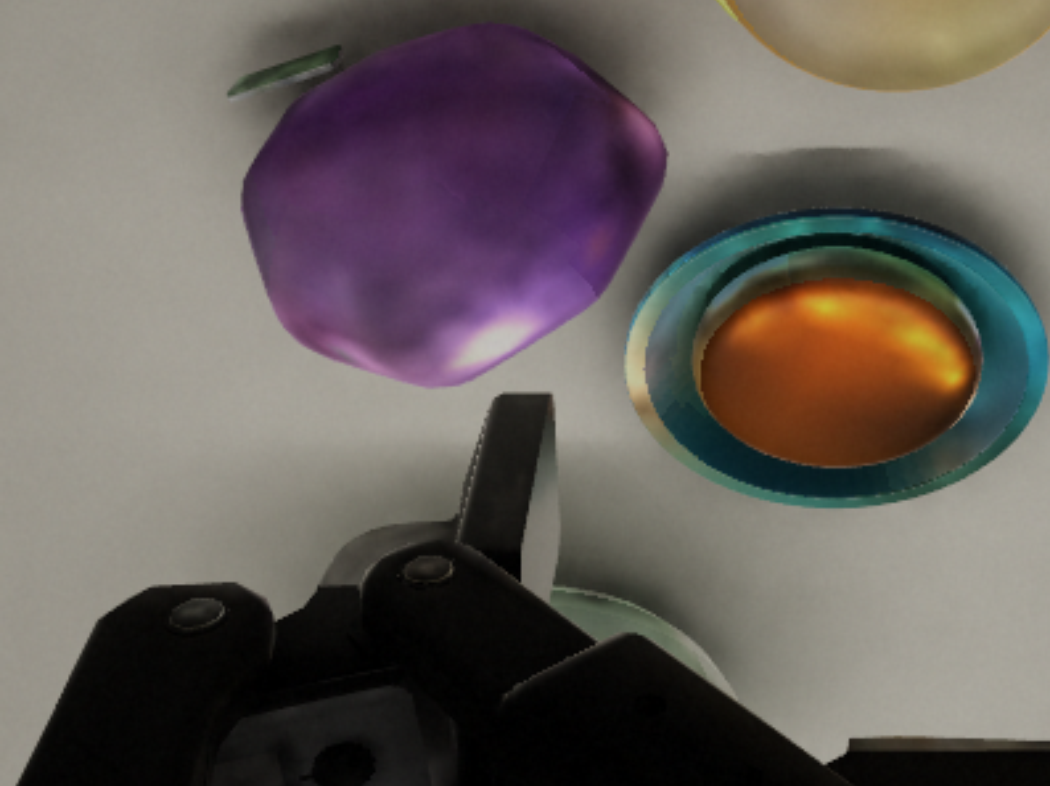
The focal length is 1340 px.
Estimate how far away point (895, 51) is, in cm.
22.2
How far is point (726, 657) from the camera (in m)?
0.425
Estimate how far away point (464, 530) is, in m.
0.127
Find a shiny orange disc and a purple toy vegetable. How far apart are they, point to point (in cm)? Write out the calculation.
Shiny orange disc: at (897, 369), depth ≈ 31.1 cm
Purple toy vegetable: at (461, 250), depth ≈ 23.9 cm
Gap in the image plane ≈ 9.3 cm
Depth gap = 31.1 − 23.9 = 7.2 cm
Total distance = √(gap in the image plane² + depth gap²) = √(9.3² + 7.2²) = 11.8 cm
